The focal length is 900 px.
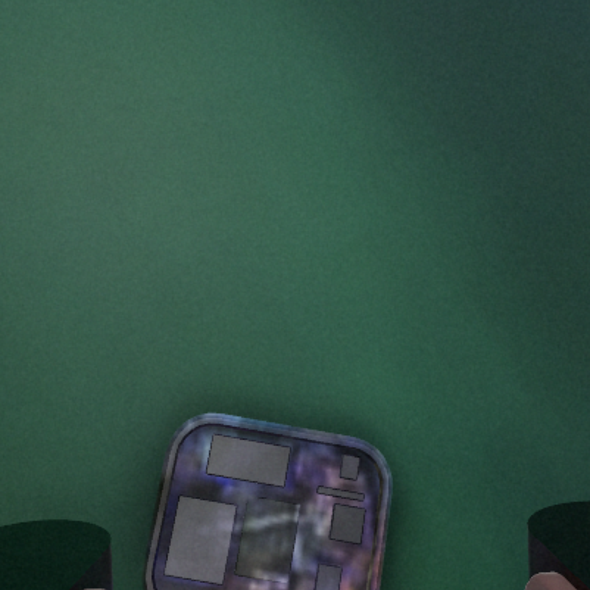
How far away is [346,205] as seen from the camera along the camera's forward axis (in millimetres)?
193

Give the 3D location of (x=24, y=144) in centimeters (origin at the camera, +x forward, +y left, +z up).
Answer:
(19.1, 5.8, 3.2)

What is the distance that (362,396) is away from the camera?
0.606ft

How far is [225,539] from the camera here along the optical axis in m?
0.17

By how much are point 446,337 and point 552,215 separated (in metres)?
0.04

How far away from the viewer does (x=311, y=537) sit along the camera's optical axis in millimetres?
172

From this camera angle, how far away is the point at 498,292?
19.1cm

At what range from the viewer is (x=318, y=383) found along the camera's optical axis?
18.5cm

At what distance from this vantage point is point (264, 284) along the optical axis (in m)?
0.19

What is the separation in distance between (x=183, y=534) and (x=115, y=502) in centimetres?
1.7

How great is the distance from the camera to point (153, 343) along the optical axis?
0.18m

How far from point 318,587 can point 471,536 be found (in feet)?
0.11

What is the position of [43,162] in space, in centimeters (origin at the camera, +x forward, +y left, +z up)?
(19.1, 5.3, 2.8)

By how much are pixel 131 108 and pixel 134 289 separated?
4.0 centimetres

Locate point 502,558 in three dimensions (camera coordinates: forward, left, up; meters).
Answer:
(0.180, -0.040, -0.050)

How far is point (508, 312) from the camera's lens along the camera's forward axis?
0.624ft
